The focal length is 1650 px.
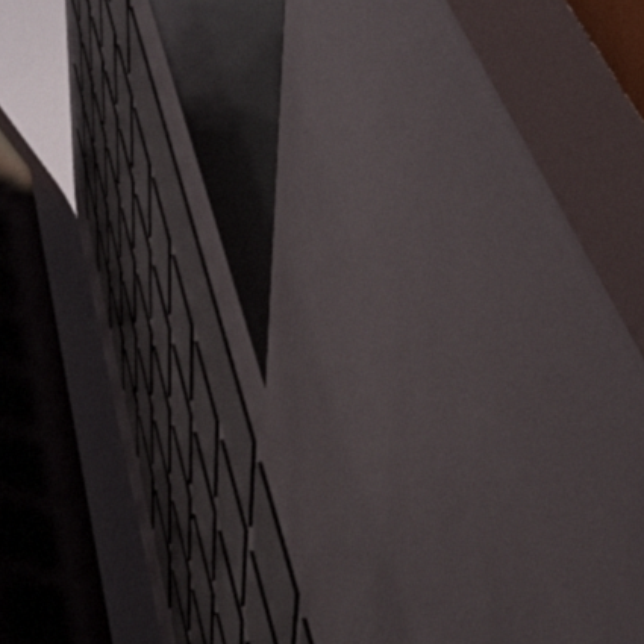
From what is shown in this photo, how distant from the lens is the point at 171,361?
9.80 inches

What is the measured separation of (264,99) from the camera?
0.16 metres

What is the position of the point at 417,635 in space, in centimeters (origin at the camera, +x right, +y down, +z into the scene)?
(0.7, 2.3, 12.4)

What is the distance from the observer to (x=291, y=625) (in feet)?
0.57

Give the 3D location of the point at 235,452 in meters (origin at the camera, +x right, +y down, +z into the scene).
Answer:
(-0.010, 0.015, 0.198)

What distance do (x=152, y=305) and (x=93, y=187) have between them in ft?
0.29

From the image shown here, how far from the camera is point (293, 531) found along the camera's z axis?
0.556 feet

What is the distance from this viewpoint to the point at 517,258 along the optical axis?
9.2cm

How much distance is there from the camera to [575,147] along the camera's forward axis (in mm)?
89

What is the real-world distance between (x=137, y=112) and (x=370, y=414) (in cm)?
14.1

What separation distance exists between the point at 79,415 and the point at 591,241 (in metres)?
0.26

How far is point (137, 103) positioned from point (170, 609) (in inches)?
3.63

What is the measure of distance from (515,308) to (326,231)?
0.156 feet

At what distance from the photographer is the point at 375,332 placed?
127mm

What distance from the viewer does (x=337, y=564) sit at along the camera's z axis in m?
0.15

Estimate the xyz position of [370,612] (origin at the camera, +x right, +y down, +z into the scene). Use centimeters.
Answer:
(0.4, 2.4, 13.9)

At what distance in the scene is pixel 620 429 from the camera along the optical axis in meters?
0.08
